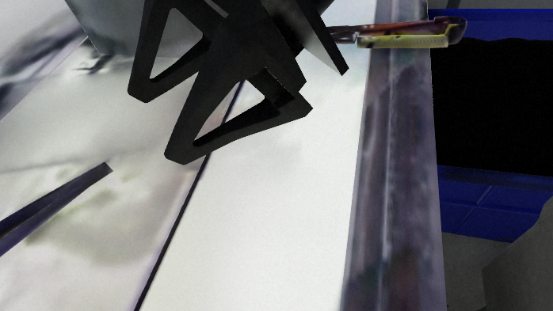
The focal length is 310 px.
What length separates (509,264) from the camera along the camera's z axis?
276 mm

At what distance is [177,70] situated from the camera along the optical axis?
20.4 centimetres

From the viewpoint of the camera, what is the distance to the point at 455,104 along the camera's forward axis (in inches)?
27.67

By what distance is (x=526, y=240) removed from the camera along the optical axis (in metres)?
0.255

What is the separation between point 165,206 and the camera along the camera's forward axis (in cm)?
17.8

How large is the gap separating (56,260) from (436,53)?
905 millimetres

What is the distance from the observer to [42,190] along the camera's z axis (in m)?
0.198

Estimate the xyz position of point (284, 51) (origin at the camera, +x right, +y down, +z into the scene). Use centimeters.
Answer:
(0.4, -4.6, 13.5)

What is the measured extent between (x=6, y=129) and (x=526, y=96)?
89.0cm

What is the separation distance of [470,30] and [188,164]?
1.006m

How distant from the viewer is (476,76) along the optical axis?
29.35 inches

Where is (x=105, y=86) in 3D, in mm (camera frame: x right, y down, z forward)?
(-139, -56, 255)

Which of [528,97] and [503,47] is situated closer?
[528,97]

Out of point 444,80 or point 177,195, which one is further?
point 444,80

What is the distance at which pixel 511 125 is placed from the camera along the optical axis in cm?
64.2

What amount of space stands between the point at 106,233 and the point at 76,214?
0.086ft
